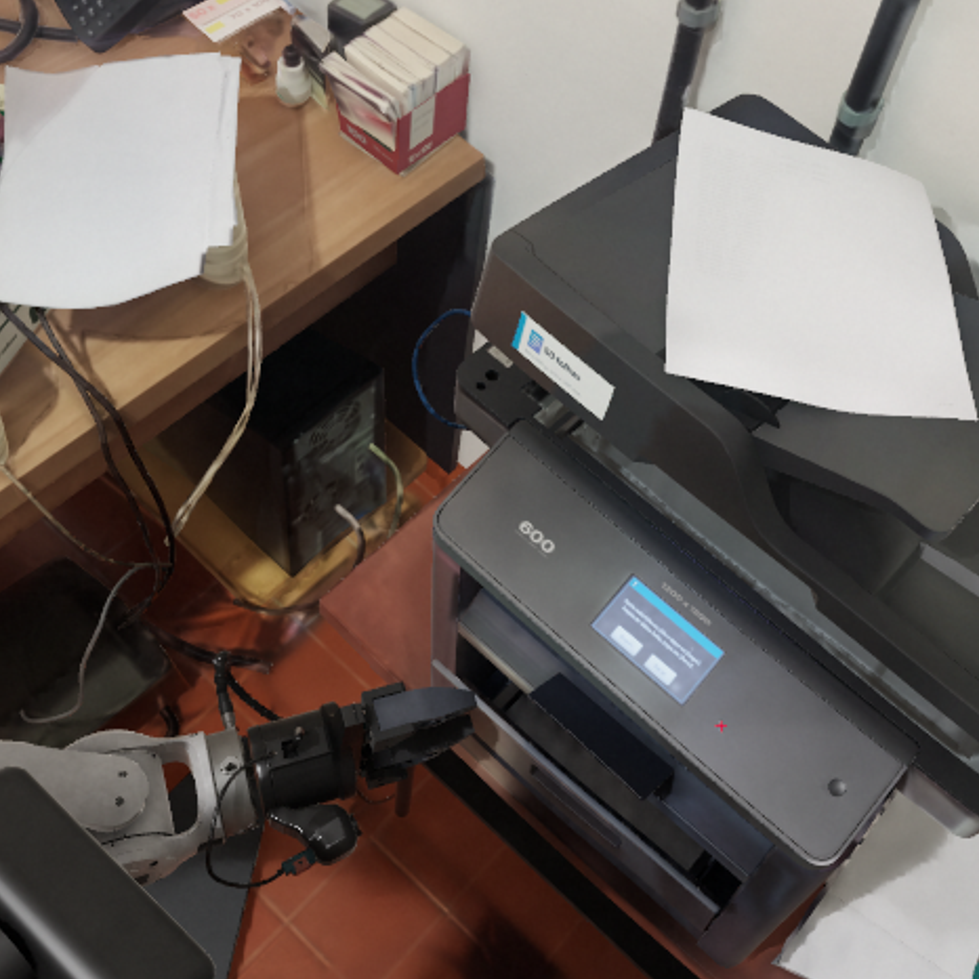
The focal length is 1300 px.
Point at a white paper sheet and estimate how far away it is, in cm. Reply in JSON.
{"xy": [150, 185], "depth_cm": 125.7}
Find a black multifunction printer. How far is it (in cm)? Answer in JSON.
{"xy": [828, 574], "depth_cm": 83.2}
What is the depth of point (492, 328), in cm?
90.2
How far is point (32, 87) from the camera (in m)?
1.341
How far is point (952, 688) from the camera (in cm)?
80.0
